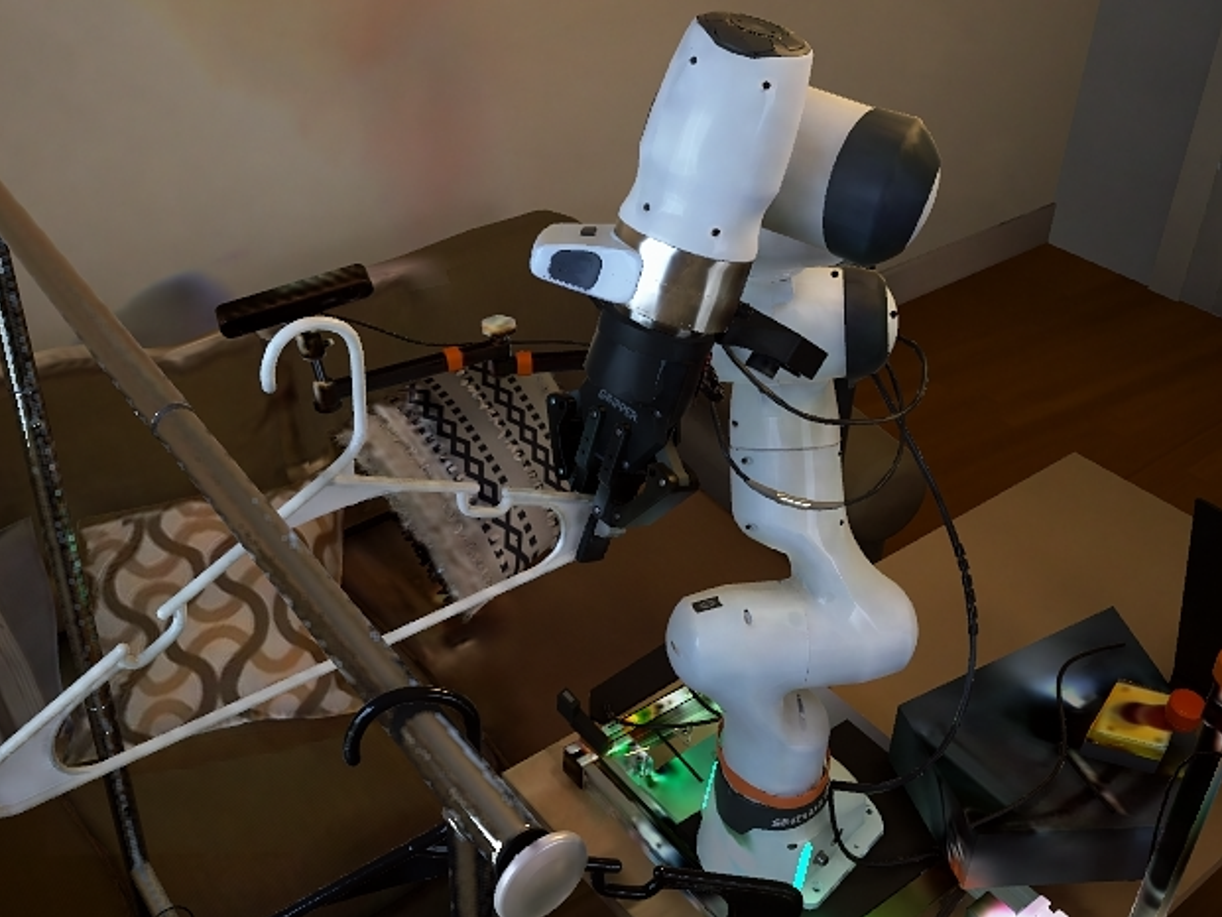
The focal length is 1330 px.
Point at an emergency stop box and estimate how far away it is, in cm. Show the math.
Position in the image: (1128, 740)
Endpoints: (1131, 769), (1152, 688)
Size in pixels = sqrt((1152 - 1131)^2 + (769 - 688)^2) = 84 px
Real size ≈ 10.0 cm
Depth = focal length * real size / size in pixels = 1330 * 10.0 / 84 = 158.3 cm
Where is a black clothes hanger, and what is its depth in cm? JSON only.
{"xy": [772, 916], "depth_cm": 69.2}
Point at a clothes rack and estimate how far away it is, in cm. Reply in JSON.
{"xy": [231, 490], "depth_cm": 64.3}
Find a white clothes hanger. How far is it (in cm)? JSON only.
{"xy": [32, 756], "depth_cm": 68.3}
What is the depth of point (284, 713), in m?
2.013
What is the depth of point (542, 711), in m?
2.143
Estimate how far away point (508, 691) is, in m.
2.174
